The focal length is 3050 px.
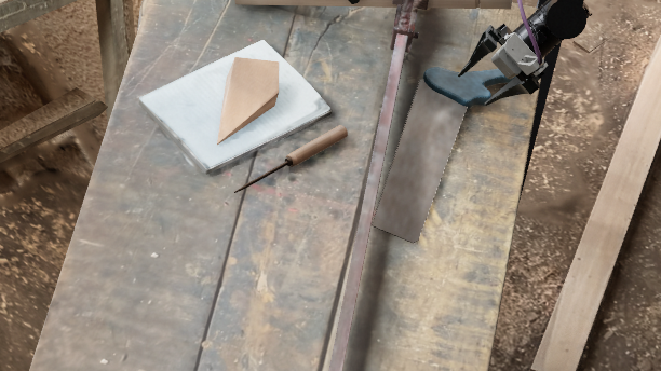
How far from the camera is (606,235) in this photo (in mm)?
5479

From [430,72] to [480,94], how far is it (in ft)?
0.270

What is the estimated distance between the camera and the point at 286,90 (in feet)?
14.708

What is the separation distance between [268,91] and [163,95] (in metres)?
0.153

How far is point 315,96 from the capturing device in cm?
448.2

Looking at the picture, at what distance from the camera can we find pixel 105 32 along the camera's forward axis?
5061 mm

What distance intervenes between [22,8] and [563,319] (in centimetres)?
113.9

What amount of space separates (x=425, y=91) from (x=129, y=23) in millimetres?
749

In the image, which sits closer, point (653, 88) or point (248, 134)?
point (248, 134)

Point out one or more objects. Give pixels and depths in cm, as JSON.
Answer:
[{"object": "tapered wooden offcut", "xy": [246, 82], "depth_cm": 444.7}, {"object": "wooden sawhorse", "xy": [22, 132], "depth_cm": 497.4}, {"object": "blue handled handsaw", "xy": [422, 164], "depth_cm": 442.4}, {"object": "white rectangular slab", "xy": [196, 127], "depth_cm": 440.4}]

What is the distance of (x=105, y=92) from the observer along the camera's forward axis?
510.3cm

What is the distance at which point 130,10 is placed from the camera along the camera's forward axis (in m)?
5.086

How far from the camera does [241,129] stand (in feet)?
14.487

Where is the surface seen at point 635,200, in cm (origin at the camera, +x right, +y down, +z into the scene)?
(55.8, 2.7, 555.9)

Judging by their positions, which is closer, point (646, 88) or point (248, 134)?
point (248, 134)

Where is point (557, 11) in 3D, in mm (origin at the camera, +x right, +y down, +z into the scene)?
(319, -244, 4263)

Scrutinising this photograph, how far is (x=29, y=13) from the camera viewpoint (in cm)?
483.8

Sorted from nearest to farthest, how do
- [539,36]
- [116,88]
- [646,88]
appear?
[539,36]
[116,88]
[646,88]
